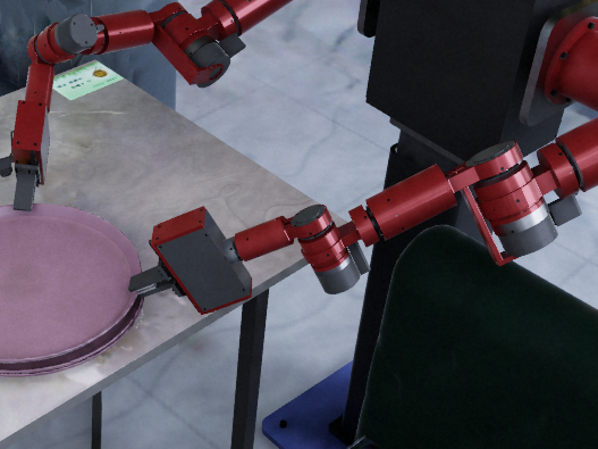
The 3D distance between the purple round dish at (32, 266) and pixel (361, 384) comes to 0.9 m.
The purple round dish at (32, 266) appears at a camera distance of 1.6 m.
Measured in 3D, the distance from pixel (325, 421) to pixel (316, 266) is 1.0 m.
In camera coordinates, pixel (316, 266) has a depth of 1.5 m.
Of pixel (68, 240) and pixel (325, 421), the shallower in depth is pixel (68, 240).
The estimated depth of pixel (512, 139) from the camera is 1.8 m.
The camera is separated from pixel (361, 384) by 2.3 m.
